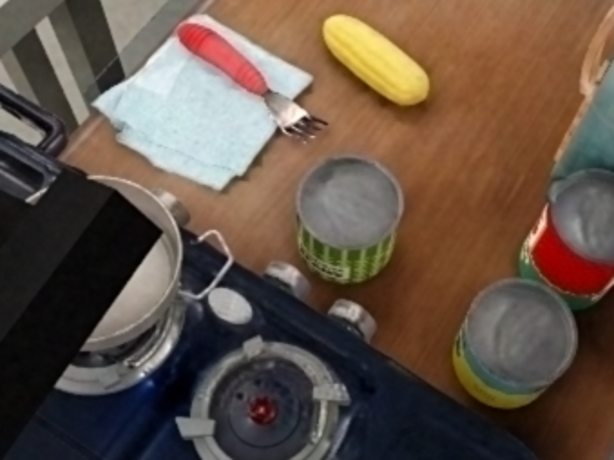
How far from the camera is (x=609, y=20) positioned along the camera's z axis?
48.3 cm

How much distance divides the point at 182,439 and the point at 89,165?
0.21 metres

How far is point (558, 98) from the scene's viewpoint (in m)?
0.58

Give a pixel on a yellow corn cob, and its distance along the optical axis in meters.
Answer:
(377, 55), 0.561 meters

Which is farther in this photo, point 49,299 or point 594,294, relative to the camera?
point 594,294

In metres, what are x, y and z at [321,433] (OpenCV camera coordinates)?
(0.009, 0.105, 0.430)

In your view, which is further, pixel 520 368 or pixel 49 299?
pixel 520 368

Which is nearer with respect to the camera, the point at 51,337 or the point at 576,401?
the point at 51,337

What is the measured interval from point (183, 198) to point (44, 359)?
30.6cm

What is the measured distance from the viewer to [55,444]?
43.4 cm

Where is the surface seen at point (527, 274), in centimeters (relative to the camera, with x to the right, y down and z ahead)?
(14.1, 2.9, 50.9)

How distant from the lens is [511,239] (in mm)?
532

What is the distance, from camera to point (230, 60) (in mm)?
568

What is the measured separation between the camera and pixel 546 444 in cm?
47.5

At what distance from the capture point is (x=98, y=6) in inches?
34.54

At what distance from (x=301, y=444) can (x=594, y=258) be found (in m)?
0.19

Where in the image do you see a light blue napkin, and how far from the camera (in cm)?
(191, 104), 57.2 cm

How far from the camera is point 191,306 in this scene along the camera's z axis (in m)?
0.47

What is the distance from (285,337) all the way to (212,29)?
0.25 m
